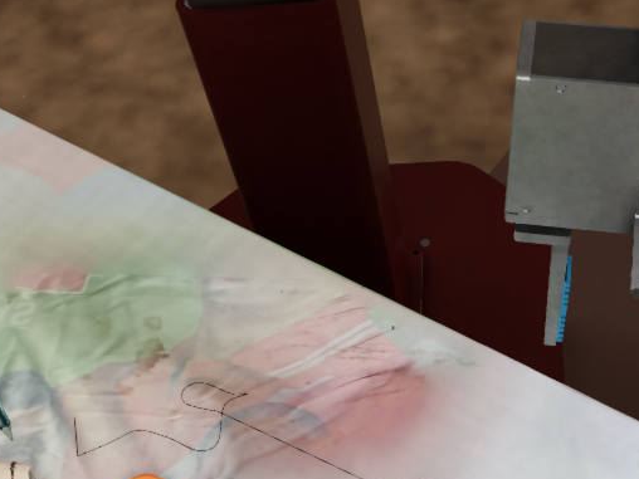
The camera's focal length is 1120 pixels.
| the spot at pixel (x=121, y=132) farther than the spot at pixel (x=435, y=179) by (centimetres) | 64 |
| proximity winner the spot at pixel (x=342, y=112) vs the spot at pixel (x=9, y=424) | spot at pixel (x=9, y=424) |
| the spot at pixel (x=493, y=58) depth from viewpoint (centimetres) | 212 |
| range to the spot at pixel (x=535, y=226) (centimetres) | 52 |
